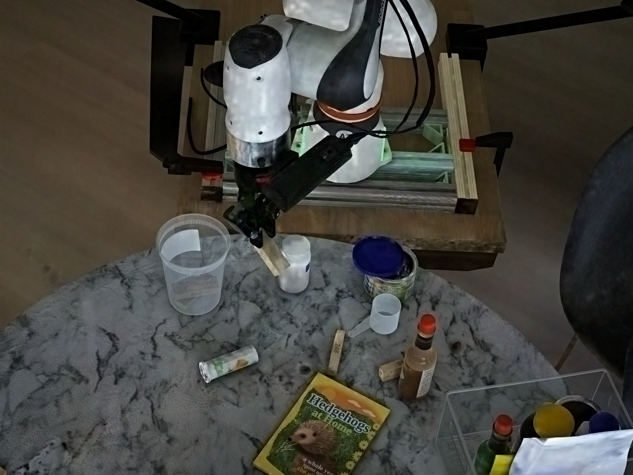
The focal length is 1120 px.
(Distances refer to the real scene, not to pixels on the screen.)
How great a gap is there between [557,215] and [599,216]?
3.150ft

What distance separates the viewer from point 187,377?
1.75m

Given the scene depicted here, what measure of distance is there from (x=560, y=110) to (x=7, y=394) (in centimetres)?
213.2

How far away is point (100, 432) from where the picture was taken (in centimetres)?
167.0

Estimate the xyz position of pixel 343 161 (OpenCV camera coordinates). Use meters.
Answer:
(0.038, -0.104, 1.530)

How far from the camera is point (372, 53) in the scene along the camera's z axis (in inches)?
57.41

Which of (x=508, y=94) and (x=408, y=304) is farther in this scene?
(x=508, y=94)

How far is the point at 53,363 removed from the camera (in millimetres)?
1746

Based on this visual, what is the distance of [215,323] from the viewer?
1.82 metres

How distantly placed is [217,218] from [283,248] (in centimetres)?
23.9

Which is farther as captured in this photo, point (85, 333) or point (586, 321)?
point (586, 321)

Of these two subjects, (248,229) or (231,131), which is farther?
(248,229)

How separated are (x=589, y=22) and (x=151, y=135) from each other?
0.86 metres

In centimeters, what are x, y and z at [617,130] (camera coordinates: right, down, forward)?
(88.9, -31.5, 330.8)

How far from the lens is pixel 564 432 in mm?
1529

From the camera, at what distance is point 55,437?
166.0 cm

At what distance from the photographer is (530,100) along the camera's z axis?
132.78 inches
